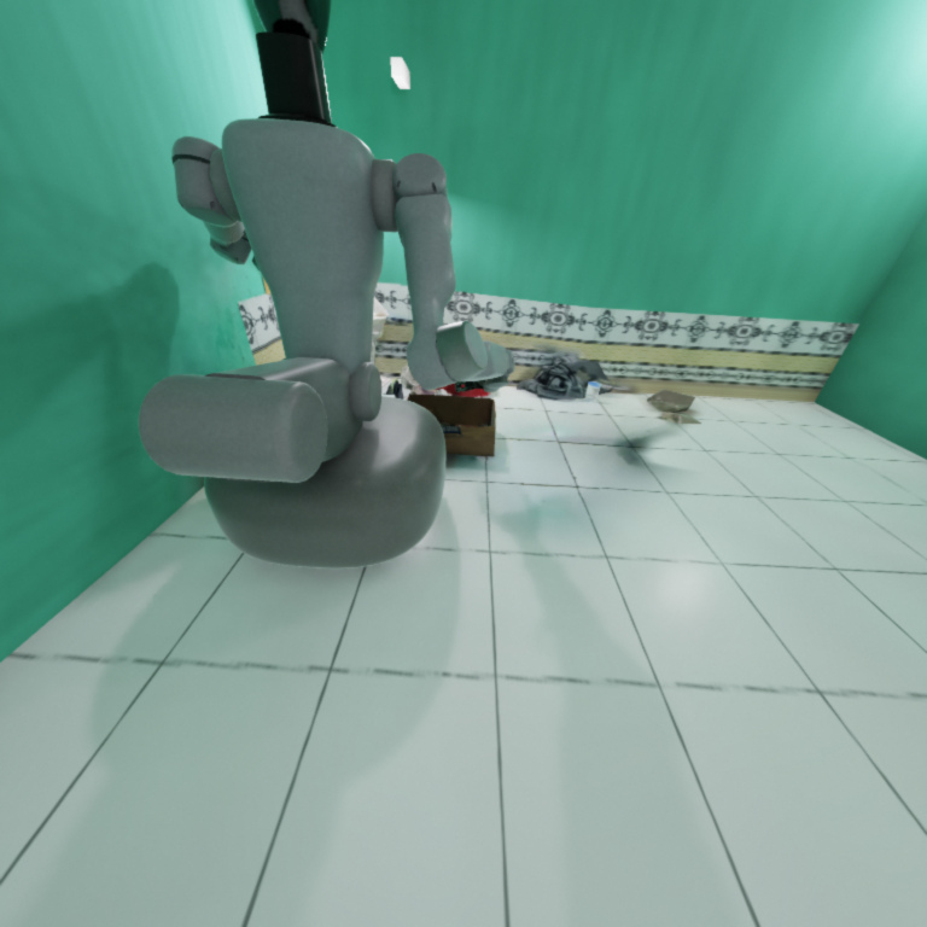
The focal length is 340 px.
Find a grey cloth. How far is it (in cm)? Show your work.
Pixel: (559, 388)
Edge pixels: (516, 384), (607, 377)
Size in pixels = √((607 − 516)² + (384 − 377)²) = 91 px
Actual size ≈ 51.4 cm
Distance = focal length × actual size ÷ size in pixels = 340 × 51.4 ÷ 91 = 192.0 cm
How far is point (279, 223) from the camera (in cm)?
60.6
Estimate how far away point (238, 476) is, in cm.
48.2
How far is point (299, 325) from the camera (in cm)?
69.5
